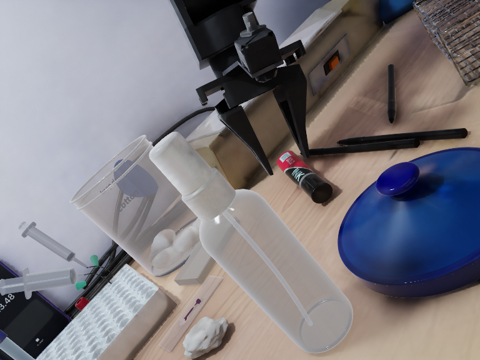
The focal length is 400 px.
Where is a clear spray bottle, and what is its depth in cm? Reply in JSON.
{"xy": [235, 242], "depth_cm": 19.5}
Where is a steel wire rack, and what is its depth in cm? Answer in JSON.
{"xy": [471, 16], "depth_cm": 30.6}
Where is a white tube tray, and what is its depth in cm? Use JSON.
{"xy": [121, 319], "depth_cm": 39.0}
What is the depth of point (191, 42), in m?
0.344
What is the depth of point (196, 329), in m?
0.306
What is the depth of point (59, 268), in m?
0.573
